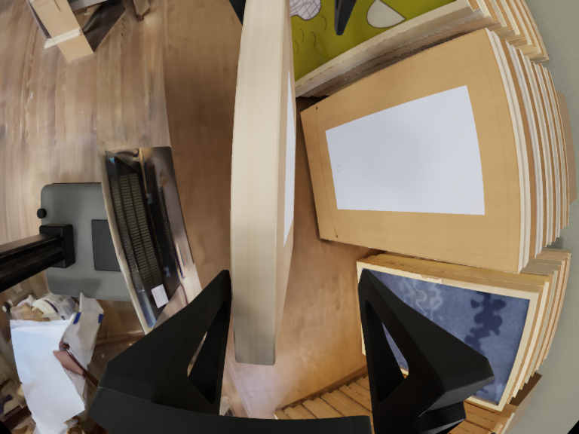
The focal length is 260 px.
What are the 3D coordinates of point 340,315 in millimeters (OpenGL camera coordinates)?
(94, -182, -459)

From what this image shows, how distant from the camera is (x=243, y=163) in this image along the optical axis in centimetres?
10.3

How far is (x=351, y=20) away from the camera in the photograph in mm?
246

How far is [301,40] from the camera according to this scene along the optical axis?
0.32 meters

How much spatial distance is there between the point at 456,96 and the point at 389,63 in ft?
0.47

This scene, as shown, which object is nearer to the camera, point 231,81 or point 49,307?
point 231,81

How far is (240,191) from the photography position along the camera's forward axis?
4.11 inches

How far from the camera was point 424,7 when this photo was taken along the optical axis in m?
0.17

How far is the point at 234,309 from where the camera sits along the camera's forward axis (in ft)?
0.36

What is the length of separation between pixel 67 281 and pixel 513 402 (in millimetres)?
1431

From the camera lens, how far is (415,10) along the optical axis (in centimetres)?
18.4

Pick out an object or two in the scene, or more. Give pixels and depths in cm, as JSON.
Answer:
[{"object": "framed artwork", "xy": [254, 321], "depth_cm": 10.9}]

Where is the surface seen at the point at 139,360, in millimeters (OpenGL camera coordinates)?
(-41, -39, -57)

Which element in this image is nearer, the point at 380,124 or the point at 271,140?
the point at 271,140

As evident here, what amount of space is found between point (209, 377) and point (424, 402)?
0.278 ft

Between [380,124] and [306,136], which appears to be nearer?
[380,124]

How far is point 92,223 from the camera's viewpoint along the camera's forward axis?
31.66 inches

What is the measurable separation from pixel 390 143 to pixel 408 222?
0.09 m
